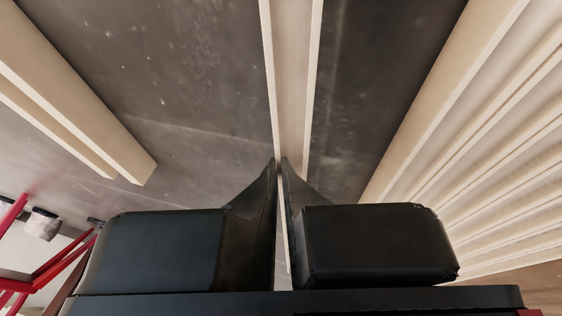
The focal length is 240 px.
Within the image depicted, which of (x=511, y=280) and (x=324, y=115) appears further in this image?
(x=511, y=280)

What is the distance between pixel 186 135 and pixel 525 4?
0.853ft

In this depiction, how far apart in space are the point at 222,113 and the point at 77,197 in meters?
0.905

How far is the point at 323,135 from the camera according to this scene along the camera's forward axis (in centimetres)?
19.7

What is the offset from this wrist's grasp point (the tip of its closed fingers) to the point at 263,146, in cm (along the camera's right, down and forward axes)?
(-1.6, -0.9, 9.2)

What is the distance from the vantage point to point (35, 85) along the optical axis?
0.195 meters

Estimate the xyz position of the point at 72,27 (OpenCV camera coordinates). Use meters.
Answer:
(-0.155, -0.097, 0.178)

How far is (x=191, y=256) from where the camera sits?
0.109ft

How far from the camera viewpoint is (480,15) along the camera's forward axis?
88 mm

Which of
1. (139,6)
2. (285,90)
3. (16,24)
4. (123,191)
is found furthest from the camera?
(123,191)

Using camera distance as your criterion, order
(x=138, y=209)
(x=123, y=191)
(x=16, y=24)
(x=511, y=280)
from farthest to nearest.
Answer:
(x=138, y=209)
(x=123, y=191)
(x=511, y=280)
(x=16, y=24)

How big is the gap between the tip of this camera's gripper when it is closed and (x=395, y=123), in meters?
0.086

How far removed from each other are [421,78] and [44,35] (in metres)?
0.282

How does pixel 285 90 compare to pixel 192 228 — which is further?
pixel 285 90

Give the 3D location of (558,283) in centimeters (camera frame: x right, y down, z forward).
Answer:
(28.8, 13.0, 24.9)

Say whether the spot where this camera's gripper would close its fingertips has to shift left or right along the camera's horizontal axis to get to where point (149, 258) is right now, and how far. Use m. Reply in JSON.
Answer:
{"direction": "left", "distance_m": 0.017}

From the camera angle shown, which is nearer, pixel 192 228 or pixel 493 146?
pixel 192 228

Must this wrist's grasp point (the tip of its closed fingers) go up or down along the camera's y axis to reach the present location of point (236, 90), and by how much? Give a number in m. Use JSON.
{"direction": "up", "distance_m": 0.049}

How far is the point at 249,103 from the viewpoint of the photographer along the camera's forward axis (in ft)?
0.629

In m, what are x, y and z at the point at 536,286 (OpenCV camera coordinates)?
(0.289, 0.145, 0.272)

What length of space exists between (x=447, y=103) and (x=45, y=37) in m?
0.289

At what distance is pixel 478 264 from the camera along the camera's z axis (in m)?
0.228

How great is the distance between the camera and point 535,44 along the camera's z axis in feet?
0.271

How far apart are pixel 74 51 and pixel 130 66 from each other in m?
0.051

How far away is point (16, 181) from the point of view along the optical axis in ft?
3.084

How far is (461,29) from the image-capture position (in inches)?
3.99
